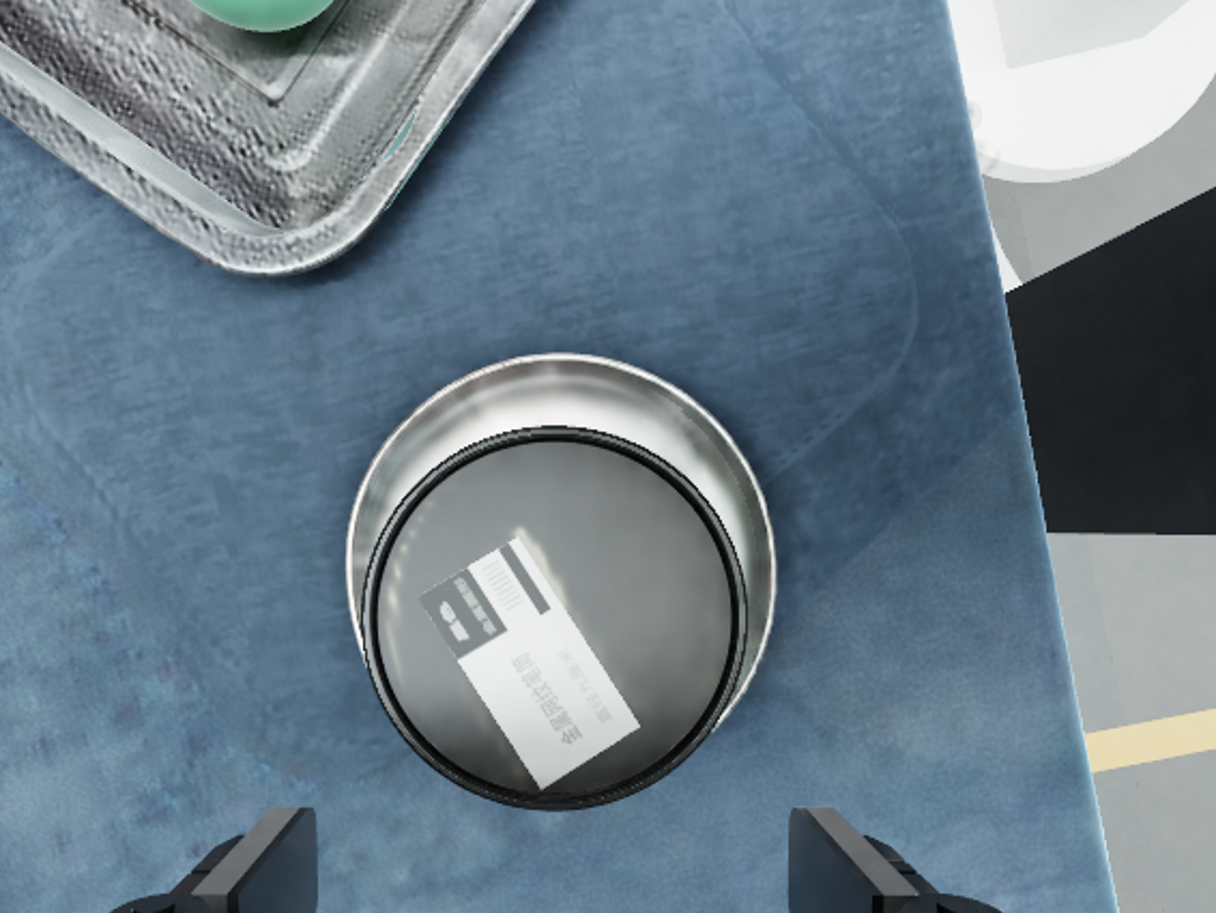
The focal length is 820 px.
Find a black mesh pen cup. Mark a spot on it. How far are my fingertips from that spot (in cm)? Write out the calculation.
Where the fingertips would meet: pixel (552, 848), depth ≈ 15.4 cm
Black mesh pen cup: pixel (529, 606), depth ≈ 17.4 cm
Ahead = object depth - fingertip depth = 17.4 - 15.4 = 2.0 cm
Right of the fingertips ≈ -0.5 cm
Down from the fingertips ≈ -4.4 cm
Total distance = √(ahead² + right² + down²) = √(2.0² + (-0.5)² + (-4.4)²) = 4.9 cm
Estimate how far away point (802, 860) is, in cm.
14.0
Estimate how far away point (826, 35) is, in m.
0.264
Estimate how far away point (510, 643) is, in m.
0.174
